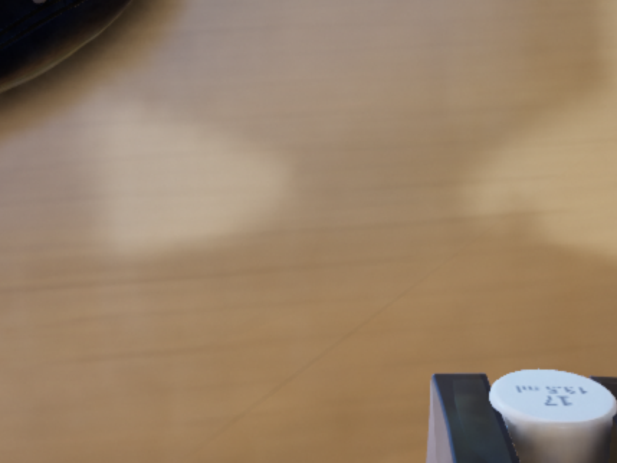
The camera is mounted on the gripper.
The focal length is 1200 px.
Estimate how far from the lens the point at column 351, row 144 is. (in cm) About 32.1cm
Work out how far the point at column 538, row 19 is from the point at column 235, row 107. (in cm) About 8.8cm
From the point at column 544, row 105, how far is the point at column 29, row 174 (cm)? About 14.0cm
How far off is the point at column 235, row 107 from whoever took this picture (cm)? About 32.6cm
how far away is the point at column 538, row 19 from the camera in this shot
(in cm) About 33.2cm
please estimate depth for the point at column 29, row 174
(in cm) About 32.1cm
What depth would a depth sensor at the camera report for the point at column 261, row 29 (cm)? About 33.2cm
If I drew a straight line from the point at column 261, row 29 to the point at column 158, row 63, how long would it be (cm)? About 3.0cm
